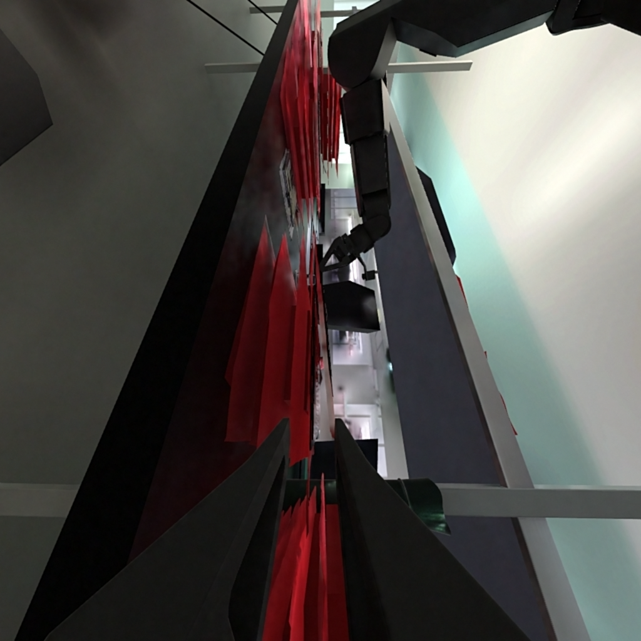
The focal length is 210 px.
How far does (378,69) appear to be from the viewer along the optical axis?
0.407 m

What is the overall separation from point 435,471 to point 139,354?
0.881 metres

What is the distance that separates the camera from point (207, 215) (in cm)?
19.3

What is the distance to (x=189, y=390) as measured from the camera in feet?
0.429

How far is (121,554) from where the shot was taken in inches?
3.61

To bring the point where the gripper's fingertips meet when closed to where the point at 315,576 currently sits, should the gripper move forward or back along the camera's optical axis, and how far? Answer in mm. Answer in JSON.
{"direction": "forward", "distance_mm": 65}

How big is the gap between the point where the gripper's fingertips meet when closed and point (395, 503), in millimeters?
56

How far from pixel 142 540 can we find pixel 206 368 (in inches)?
3.34

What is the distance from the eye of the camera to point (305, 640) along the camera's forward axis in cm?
13.3

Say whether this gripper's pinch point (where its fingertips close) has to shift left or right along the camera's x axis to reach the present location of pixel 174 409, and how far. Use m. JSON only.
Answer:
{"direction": "left", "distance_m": 0.077}

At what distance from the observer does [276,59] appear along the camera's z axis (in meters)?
0.390

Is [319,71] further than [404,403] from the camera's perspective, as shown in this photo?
No

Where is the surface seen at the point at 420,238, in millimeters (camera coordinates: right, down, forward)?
(374, -306, 799)

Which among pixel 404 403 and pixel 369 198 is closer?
pixel 369 198

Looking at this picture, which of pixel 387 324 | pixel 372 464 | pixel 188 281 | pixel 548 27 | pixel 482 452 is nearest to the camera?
pixel 188 281

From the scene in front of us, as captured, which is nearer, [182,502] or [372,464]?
[182,502]

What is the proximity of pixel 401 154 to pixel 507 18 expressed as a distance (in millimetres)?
667

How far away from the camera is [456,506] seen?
1.226 ft

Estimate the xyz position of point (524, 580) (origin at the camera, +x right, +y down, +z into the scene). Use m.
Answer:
(0.368, 0.470, 0.386)

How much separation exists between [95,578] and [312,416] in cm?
12.5

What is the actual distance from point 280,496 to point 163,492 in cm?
7.5

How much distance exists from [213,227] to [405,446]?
1.113 metres

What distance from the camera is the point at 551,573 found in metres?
0.335

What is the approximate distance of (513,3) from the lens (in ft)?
1.005

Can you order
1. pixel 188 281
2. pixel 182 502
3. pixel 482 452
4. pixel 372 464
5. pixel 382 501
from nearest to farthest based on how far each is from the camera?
1. pixel 382 501
2. pixel 182 502
3. pixel 188 281
4. pixel 482 452
5. pixel 372 464

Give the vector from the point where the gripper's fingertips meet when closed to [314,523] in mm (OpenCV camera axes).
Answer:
(-3, 196, 158)

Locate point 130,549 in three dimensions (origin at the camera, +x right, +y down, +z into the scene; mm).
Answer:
(-82, 99, 92)
